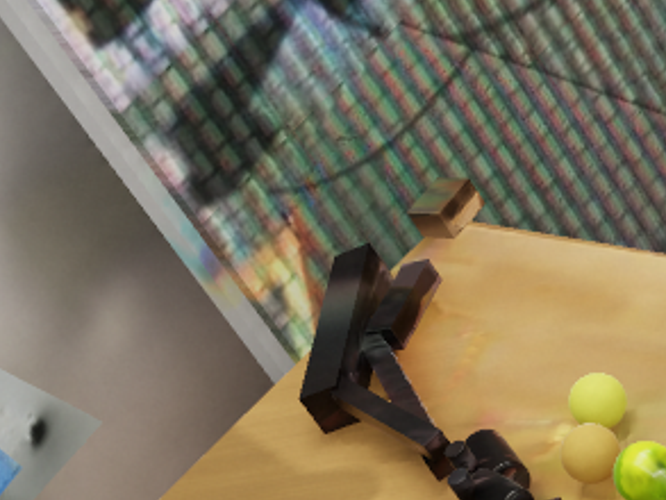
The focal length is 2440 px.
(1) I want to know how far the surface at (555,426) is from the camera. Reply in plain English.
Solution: Somewhere near 257 centimeters.
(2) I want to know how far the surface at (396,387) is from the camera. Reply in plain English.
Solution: Somewhere near 274 centimeters.
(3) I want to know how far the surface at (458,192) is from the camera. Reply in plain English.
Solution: Somewhere near 299 centimeters.
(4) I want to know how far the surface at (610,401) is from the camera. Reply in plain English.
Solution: Somewhere near 248 centimeters.
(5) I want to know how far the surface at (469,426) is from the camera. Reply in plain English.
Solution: Somewhere near 266 centimeters.
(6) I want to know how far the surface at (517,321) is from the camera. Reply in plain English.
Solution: Somewhere near 277 centimeters.
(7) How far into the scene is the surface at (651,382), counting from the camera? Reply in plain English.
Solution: About 254 centimeters.
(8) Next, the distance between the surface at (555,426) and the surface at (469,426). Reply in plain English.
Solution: Roughly 12 centimeters in a straight line.
